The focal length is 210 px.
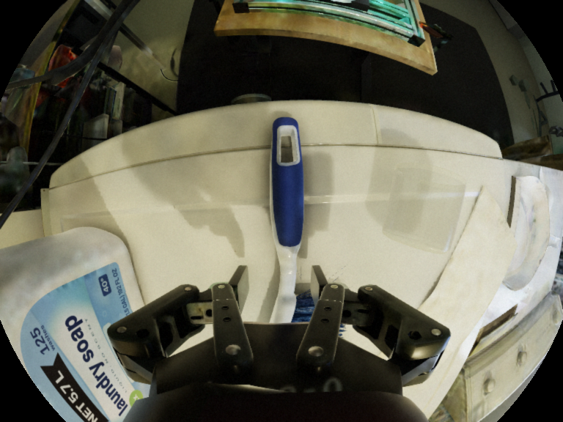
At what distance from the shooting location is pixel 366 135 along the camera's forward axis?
0.165m

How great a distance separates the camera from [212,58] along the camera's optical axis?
3.652ft

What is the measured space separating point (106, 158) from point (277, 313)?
0.797 feet

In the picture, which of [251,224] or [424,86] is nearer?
[251,224]

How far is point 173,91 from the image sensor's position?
1.143m

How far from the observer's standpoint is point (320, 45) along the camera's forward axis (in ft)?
3.568

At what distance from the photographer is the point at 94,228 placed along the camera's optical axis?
16.8 centimetres

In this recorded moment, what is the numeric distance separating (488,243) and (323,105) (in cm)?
26.2

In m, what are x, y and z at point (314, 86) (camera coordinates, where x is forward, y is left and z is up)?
(1.121, -0.207, 0.771)

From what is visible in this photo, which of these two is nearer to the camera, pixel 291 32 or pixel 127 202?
pixel 127 202

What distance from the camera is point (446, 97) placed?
1.085 metres

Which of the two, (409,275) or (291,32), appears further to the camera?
(291,32)

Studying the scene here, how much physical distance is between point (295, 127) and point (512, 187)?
1.610ft

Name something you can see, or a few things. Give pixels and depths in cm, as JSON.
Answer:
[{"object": "clear plastic cup", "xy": [412, 195], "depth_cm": 12.3}, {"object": "whitish semicircular tray", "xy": [514, 210], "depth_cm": 23.9}]

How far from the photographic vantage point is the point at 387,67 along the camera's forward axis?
1086mm

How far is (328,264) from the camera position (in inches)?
7.06

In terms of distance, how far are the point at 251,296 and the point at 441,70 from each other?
201.9cm

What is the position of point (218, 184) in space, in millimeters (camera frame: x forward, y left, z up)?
(172, 54, 23)
